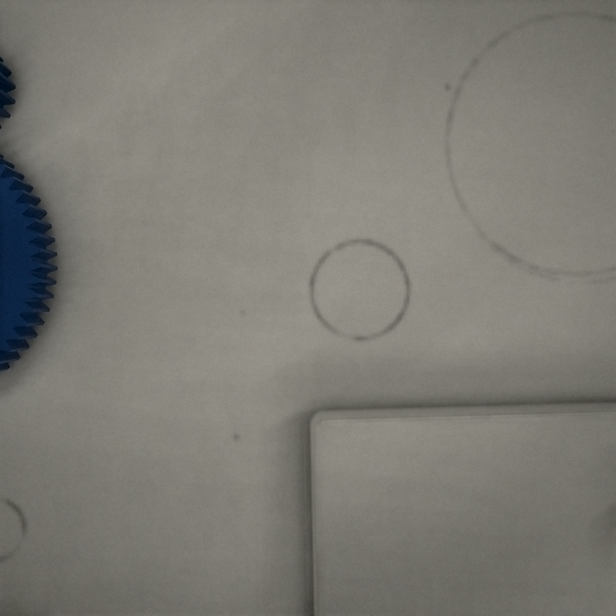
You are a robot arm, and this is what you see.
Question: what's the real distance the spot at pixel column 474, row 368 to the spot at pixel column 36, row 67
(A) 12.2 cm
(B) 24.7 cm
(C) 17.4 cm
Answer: A

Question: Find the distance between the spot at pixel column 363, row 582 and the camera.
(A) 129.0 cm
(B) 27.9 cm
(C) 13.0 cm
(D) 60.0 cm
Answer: C

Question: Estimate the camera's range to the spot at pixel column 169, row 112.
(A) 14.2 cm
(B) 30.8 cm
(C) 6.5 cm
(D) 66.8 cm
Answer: A

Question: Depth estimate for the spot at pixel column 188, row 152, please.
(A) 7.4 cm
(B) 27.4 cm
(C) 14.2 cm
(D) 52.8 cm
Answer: C

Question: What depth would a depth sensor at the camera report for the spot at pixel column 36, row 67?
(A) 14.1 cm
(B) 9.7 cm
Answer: A

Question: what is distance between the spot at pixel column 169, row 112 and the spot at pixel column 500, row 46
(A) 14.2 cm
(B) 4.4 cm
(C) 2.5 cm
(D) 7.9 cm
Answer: D

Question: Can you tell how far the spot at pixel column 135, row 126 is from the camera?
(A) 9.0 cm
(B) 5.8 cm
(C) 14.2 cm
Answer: C

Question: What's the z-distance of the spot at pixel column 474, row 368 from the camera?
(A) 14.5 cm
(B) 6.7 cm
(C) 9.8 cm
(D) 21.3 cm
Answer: A

